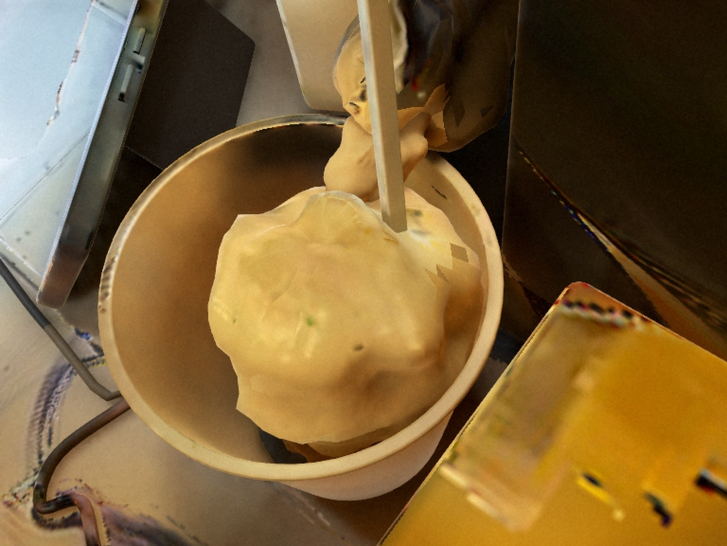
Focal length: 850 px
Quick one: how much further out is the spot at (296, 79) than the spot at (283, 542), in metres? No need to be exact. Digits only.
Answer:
0.07
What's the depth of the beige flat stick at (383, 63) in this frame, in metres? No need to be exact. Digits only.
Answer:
0.13
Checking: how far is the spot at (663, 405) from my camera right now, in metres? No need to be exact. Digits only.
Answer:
0.14
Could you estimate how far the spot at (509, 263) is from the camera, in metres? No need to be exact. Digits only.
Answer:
0.21
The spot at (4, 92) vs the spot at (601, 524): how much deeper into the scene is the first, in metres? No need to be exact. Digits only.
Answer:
0.19
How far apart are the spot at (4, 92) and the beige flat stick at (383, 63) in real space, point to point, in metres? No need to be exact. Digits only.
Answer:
0.25
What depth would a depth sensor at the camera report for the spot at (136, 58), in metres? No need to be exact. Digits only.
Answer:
0.25
